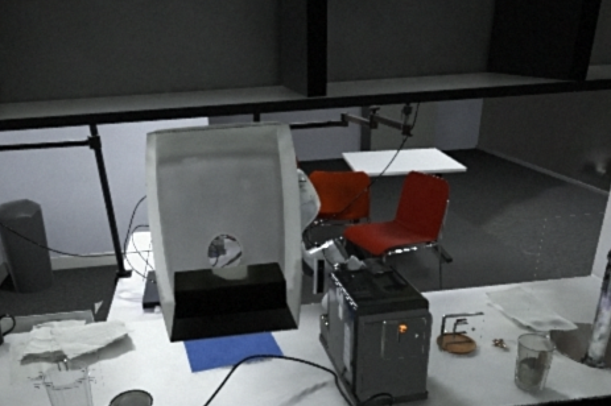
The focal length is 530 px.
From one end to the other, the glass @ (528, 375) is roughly 0.13 meters.
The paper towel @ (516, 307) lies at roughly 1.58 meters from the camera.
